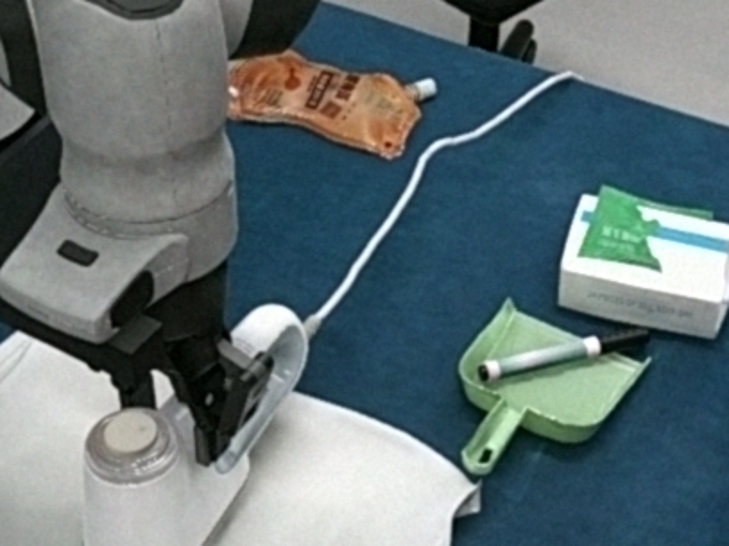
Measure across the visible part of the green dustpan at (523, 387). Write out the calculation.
Physical size: about 11.6 cm
Endpoints: (471, 346), (589, 438)
Size in pixels = sqrt((589 - 471)^2 + (438 - 346)^2) = 150 px
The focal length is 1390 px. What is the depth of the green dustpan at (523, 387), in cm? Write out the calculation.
Depth = focal length * physical size / size in pixels = 1390 * 11.6 / 150 = 107.5 cm
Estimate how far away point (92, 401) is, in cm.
99.3
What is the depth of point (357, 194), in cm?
119.9
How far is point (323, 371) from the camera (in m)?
1.045
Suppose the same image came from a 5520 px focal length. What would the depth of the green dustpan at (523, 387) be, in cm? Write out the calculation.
Depth = focal length * physical size / size in pixels = 5520 * 11.6 / 150 = 426.9 cm
